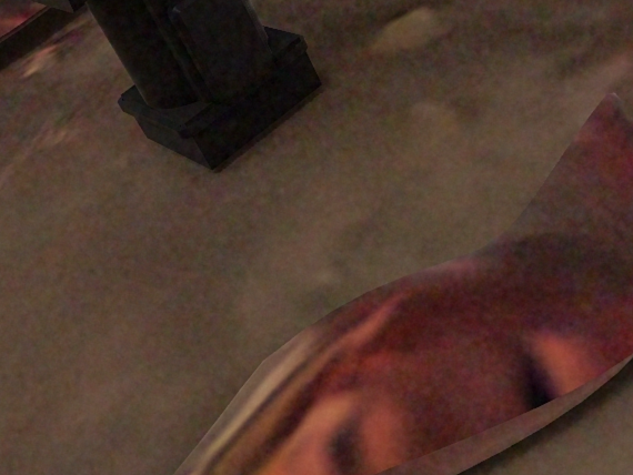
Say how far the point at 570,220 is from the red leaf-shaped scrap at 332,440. around 91 mm
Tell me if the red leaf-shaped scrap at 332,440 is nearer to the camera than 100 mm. no
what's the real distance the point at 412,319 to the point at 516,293 around 25 mm
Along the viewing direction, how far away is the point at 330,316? around 281 mm
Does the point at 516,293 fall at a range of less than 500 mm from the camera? yes
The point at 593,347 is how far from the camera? around 232 mm
